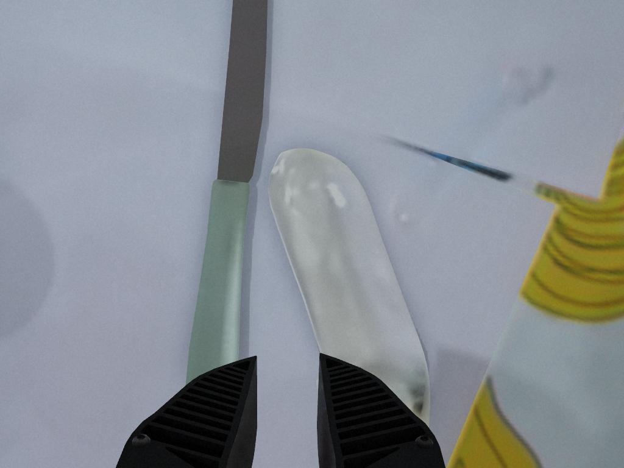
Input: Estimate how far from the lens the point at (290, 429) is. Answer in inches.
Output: 12.2 in
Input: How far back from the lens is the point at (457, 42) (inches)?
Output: 11.2 in
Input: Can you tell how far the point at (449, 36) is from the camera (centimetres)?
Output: 28.5 cm
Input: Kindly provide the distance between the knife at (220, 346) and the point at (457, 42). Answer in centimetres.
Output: 15.1 cm
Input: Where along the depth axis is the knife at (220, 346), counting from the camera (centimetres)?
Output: 28.9 cm
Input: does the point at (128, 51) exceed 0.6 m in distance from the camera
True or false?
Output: False
